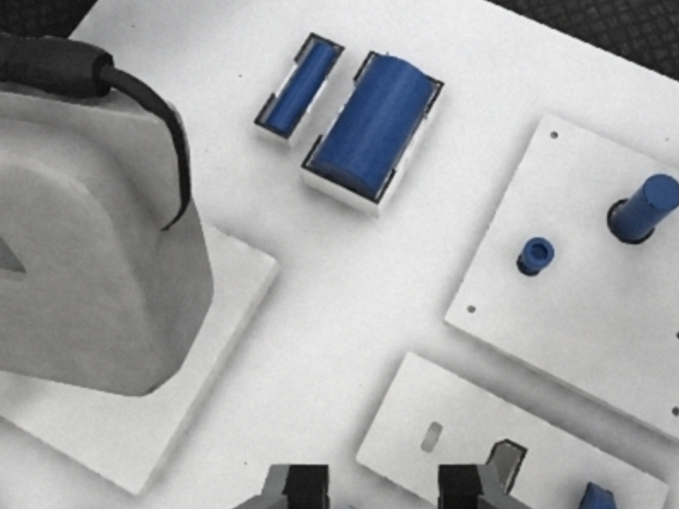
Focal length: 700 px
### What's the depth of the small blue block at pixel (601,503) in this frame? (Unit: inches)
10.1 inches

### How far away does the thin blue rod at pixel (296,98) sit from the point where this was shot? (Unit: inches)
12.6 inches

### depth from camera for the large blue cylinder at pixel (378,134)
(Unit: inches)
11.6 inches

